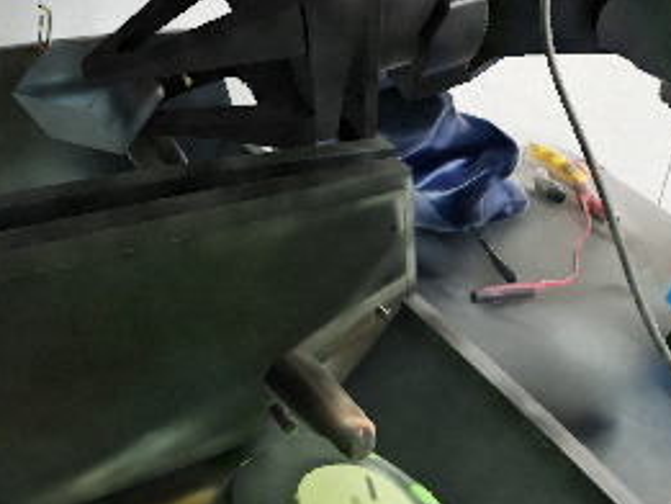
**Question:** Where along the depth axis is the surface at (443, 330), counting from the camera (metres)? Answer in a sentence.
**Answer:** The image puts the surface at (443, 330) at a depth of 0.227 m.

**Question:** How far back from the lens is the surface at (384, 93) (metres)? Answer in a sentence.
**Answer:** The surface at (384, 93) lies at roughly 0.275 m from the camera.

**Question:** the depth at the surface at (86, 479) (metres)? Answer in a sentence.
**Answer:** The surface at (86, 479) lies at roughly 0.176 m from the camera.

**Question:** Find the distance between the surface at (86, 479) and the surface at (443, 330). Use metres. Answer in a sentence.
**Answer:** The surface at (443, 330) lies at a distance from the surface at (86, 479) of about 0.146 m.

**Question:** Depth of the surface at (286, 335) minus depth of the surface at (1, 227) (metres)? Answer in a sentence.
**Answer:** Compared with the surface at (1, 227), the surface at (286, 335) is farther from the lens by 0.071 m.

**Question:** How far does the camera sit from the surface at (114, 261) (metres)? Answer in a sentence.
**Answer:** The depth of the surface at (114, 261) is 0.134 m.

